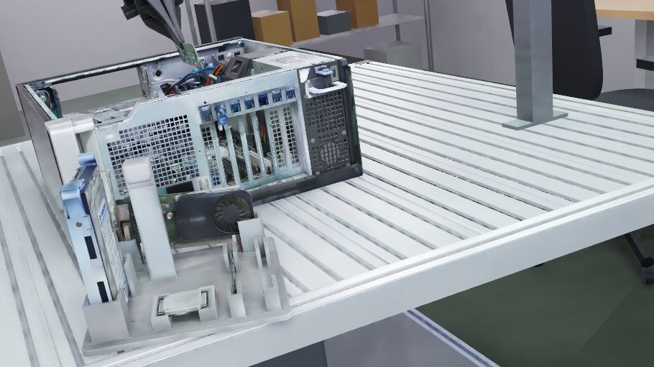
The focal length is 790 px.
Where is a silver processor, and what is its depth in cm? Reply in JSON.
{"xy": [185, 303], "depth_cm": 79.5}
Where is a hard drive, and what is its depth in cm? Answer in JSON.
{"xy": [89, 233], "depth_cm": 74.3}
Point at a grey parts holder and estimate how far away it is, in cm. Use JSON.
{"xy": [250, 257], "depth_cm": 92.2}
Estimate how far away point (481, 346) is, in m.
2.261
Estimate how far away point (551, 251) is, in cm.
89.5
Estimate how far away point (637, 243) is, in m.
2.481
